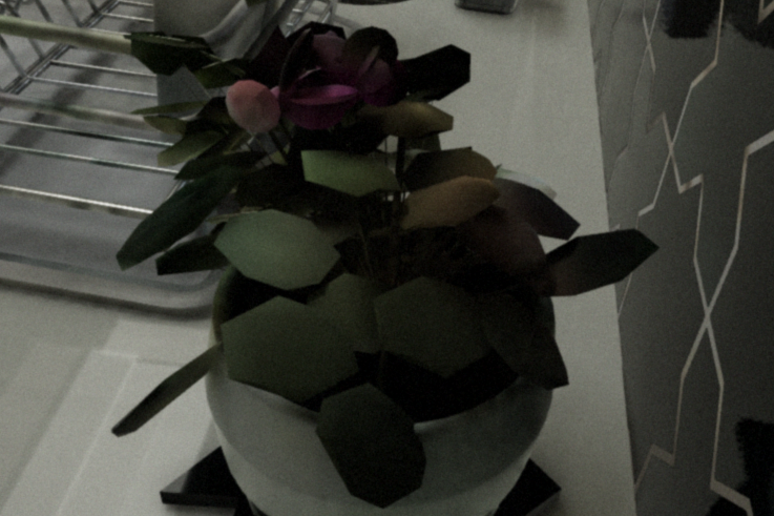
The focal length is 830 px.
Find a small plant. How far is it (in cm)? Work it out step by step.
Pixel: (380, 362)
Endpoints: (216, 428), (450, 44)
Span in pixels = √((450 - 216)² + (428 - 44)²) = 450 px
True span ≈ 15.3 cm
Depth = focal length · true span / span in pixels = 830 · 15.3 / 450 = 28.2 cm
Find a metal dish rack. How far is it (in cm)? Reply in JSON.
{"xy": [93, 37], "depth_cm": 34.0}
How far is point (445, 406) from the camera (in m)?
0.256
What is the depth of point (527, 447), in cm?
27.3
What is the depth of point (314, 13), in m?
0.651
